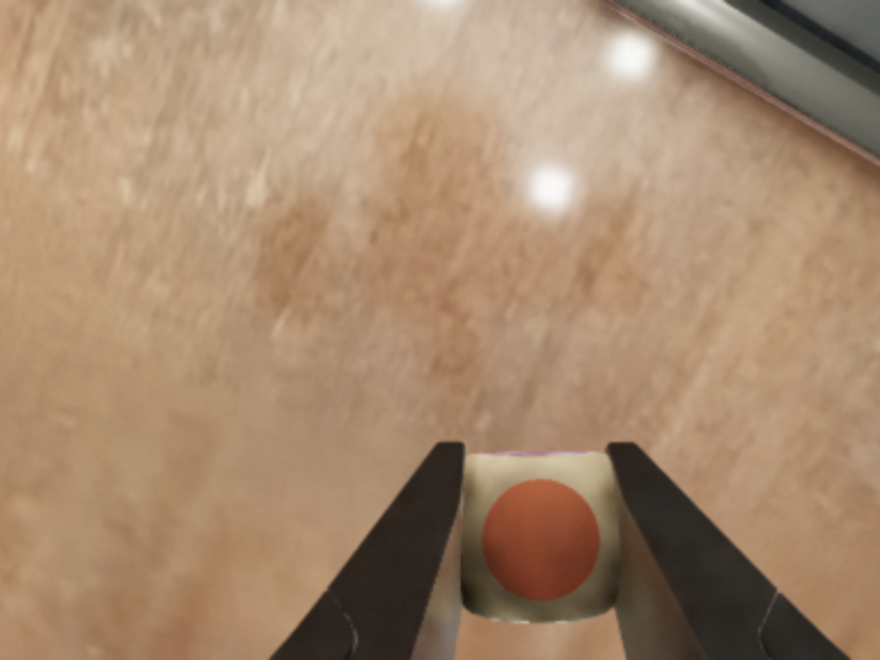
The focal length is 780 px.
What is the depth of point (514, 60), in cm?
18.7
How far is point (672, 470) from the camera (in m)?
0.22
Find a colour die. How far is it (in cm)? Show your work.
Location: (523, 548)
Endpoints: (540, 452), (540, 622)
Apparent size = 622 − 452 = 170 px
Real size ≈ 2.1 cm
Distance = focal length × real size ÷ apparent size = 780 × 2.1 ÷ 170 = 9.6 cm
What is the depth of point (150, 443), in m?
0.21
